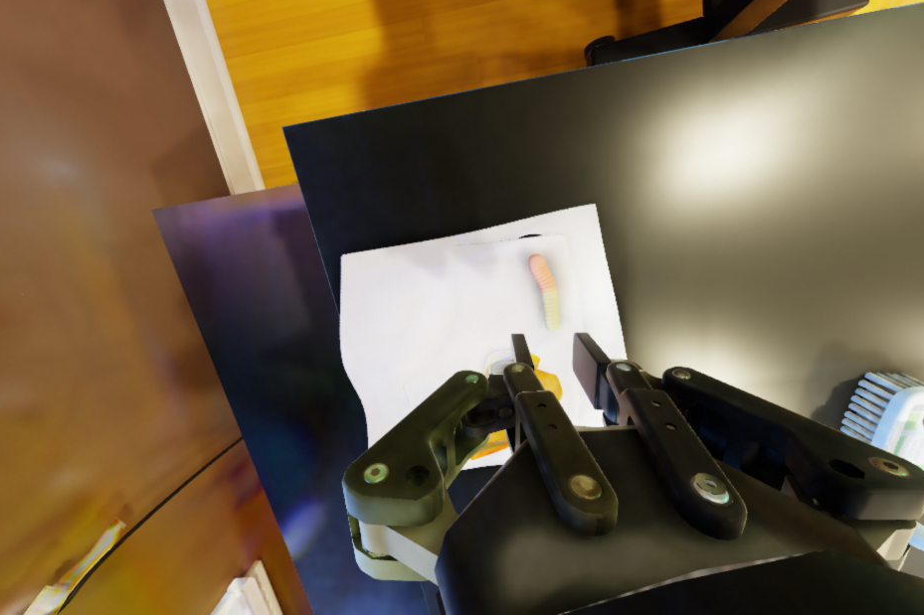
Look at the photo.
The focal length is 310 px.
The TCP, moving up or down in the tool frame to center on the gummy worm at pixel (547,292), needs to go 1.9 cm up.
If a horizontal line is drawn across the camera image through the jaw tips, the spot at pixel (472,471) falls below it.
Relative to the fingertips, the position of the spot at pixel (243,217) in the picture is higher.
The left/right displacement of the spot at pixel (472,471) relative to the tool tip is 4.5 cm left.
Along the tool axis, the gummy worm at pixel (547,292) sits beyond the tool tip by 4.9 cm.
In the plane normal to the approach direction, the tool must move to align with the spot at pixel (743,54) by 11.4 cm right and 15.9 cm up.
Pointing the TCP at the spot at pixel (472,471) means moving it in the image down.
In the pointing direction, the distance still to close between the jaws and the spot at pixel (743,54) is 5.8 cm.
